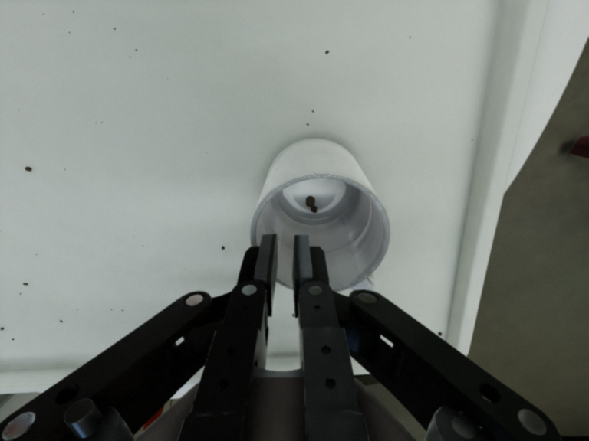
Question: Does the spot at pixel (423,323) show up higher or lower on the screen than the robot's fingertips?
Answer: lower

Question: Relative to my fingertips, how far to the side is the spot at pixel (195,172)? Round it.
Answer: 3 in to the left

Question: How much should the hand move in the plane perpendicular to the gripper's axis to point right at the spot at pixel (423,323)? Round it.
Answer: 6 in to the right, 7 in down

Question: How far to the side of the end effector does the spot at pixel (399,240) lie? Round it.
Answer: 4 in to the right

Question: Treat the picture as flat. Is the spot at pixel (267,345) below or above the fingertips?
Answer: below

